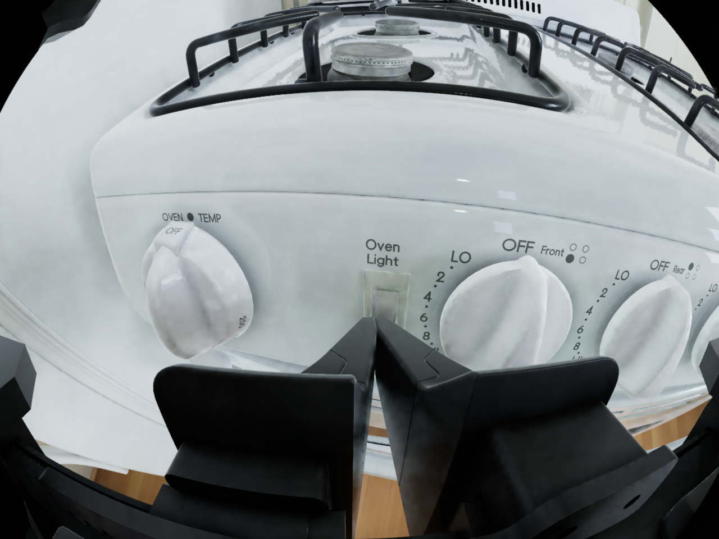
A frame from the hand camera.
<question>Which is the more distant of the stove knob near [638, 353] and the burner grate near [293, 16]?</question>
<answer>The burner grate.</answer>
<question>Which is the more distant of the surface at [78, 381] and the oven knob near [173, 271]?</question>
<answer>The surface at [78, 381].</answer>
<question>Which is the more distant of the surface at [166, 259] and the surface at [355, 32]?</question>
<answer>The surface at [355, 32].</answer>
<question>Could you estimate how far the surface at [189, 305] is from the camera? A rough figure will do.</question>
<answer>11 cm.</answer>
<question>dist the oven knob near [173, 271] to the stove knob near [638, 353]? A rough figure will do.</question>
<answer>19 cm.</answer>
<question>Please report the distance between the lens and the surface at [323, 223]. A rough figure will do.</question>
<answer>11 cm.</answer>
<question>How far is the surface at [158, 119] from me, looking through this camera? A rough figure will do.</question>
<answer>12 cm.</answer>
